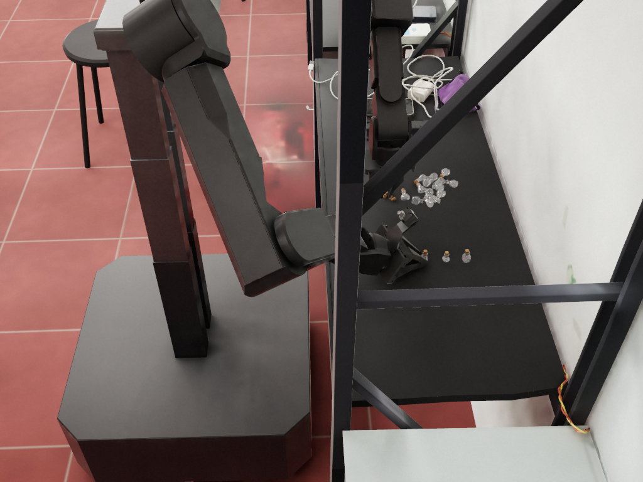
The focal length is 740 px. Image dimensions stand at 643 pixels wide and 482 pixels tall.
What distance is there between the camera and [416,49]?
2039mm

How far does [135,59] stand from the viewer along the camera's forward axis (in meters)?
1.291

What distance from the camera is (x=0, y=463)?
194.1 cm

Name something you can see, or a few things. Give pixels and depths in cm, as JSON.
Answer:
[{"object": "white charging cable", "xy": [425, 77], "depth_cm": 188.0}]

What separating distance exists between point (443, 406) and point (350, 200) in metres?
1.354

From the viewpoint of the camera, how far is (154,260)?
1.639 m

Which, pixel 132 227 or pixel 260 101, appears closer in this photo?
pixel 132 227

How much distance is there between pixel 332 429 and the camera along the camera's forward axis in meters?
1.222

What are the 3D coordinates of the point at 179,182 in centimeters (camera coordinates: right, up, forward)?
(-31.0, 12.8, 160.5)

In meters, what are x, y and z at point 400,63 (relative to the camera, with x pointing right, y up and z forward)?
(0.151, 0.339, 1.411)

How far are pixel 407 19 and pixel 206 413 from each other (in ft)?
3.316

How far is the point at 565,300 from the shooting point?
1000 mm

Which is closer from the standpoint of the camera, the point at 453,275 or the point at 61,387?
the point at 453,275

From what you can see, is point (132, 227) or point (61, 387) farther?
point (132, 227)

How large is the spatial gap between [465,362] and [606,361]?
266mm

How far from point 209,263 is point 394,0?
1003 millimetres

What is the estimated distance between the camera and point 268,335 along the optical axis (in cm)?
193.5

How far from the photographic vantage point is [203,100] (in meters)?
1.052
